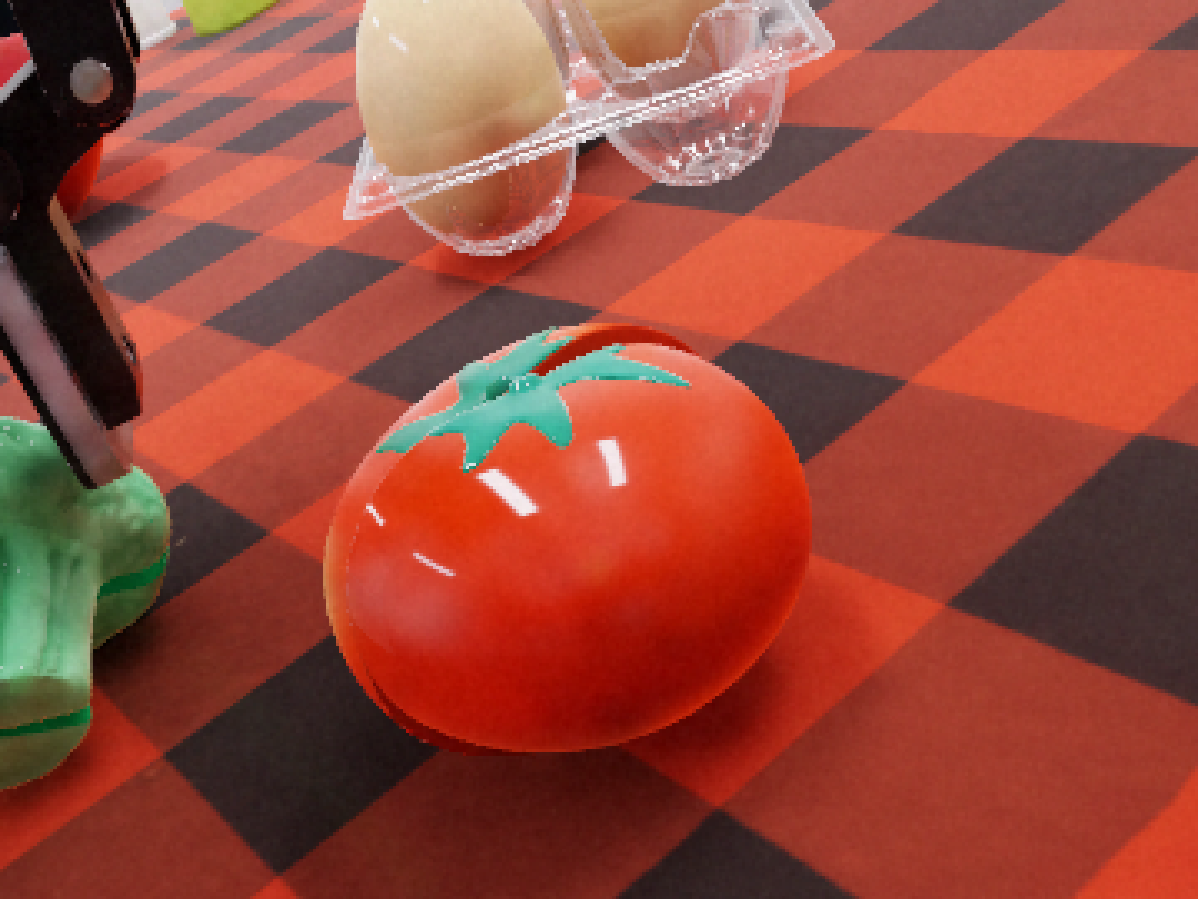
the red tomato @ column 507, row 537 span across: 54 millimeters.
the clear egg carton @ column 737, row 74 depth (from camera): 311 millimeters.
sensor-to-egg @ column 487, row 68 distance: 317 millimeters.
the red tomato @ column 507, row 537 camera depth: 161 millimeters.
